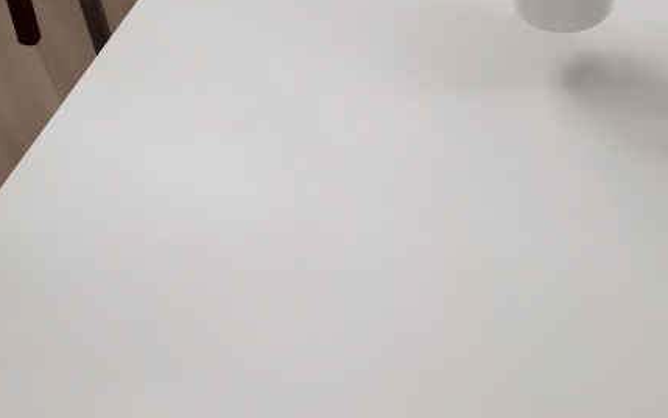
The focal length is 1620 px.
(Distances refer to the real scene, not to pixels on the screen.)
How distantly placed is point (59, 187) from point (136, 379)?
0.573ft

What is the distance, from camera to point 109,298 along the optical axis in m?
1.014

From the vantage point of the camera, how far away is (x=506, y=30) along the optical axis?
113.6 cm

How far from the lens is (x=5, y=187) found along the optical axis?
1089mm

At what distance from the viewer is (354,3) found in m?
1.174

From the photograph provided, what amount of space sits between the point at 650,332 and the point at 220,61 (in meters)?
0.375

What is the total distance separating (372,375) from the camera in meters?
0.952

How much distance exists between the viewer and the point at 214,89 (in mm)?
1130

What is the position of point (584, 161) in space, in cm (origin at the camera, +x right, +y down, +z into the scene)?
(16.1, -3.1, 104.5)

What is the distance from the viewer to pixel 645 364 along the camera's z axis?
93.5 cm

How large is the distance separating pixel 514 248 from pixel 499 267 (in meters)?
0.017

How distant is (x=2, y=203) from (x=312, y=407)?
27.6 cm

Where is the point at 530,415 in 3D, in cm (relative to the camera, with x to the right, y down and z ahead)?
(11.0, 11.6, 92.1)

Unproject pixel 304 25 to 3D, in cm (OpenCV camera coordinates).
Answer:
(-2.1, -13.2, 116.4)

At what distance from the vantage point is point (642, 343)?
94.5 cm

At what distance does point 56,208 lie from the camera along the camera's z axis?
107.1 cm
